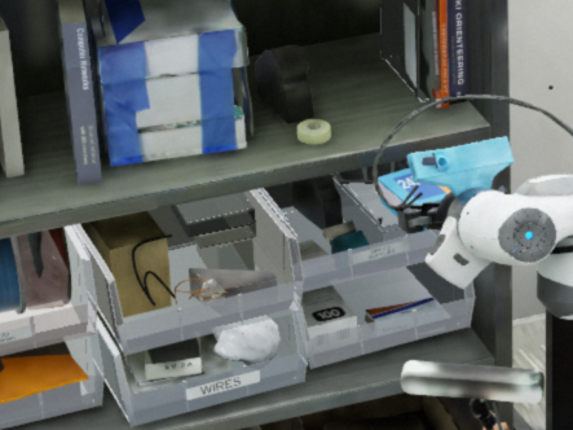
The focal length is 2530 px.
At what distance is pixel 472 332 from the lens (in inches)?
150.01

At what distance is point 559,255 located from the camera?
315.0 centimetres

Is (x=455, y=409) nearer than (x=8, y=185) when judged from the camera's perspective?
No

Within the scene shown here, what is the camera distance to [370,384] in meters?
3.70

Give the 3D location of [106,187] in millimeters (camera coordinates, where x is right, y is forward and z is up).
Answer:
(-246, 3460, 38)

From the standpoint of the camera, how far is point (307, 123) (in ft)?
11.68

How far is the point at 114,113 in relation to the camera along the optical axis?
3475 mm

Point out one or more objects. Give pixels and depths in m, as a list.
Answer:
- taped white box (145,62): 3.454 m

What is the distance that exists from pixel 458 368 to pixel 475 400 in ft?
0.16

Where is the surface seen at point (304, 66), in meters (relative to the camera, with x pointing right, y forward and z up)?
(0.026, 3.568, 0.209)

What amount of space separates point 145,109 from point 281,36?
0.39 metres

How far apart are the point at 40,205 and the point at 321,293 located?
576mm

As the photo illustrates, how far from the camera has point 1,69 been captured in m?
3.42

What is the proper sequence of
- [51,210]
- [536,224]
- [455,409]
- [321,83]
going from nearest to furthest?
1. [536,224]
2. [51,210]
3. [321,83]
4. [455,409]

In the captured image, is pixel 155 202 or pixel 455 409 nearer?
pixel 155 202

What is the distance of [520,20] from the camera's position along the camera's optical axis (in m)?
5.32

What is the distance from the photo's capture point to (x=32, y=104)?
12.127 ft

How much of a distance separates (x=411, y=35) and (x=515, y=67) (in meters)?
1.80
